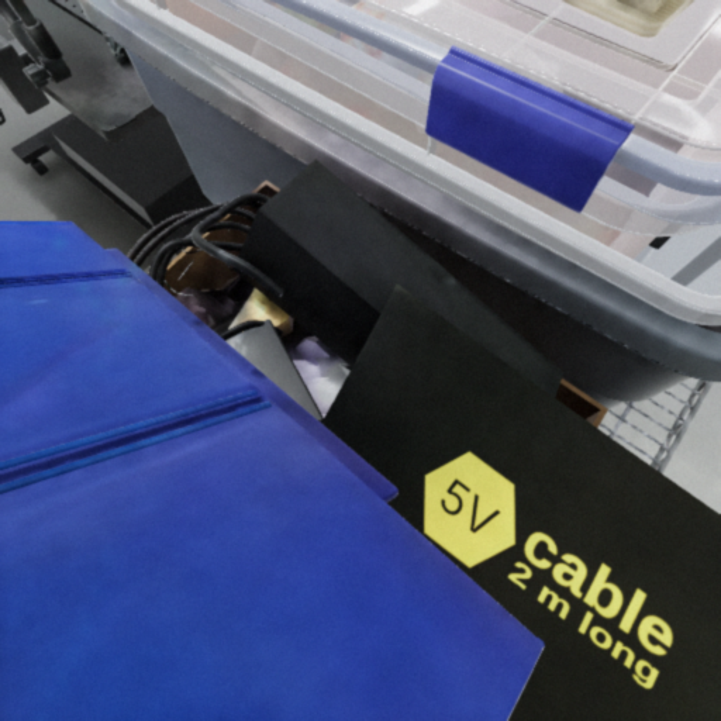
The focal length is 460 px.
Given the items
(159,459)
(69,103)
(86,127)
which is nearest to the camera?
(159,459)

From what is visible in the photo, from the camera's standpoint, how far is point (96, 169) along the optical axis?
4.629 feet

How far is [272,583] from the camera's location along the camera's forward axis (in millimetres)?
94

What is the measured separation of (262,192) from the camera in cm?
38.6

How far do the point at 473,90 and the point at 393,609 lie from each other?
0.238 m

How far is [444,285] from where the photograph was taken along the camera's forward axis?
272 mm

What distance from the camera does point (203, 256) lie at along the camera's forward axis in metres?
0.373

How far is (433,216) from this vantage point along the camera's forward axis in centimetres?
29.2

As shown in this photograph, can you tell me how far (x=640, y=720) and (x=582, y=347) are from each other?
0.698 ft

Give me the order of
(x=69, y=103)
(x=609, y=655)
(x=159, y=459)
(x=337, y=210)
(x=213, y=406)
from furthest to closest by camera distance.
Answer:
(x=69, y=103) → (x=337, y=210) → (x=609, y=655) → (x=213, y=406) → (x=159, y=459)

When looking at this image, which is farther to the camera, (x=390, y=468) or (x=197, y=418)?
(x=390, y=468)

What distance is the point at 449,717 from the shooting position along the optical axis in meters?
0.078

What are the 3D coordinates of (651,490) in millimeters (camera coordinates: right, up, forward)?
(130, -58, 205)

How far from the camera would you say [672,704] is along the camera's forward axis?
19.7 centimetres

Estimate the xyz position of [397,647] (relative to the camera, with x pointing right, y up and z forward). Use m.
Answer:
(0.007, -0.054, 0.087)

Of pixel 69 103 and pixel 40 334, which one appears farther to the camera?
pixel 69 103

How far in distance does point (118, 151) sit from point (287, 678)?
5.598ft

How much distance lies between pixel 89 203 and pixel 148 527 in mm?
1828

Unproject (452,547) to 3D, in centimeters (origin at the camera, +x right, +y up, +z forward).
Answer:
(4.3, -8.8, 21.6)

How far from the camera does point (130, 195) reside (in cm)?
135.7

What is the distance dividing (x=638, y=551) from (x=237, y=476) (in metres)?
0.186

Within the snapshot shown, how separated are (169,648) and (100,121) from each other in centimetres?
80.6

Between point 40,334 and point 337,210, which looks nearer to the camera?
point 40,334
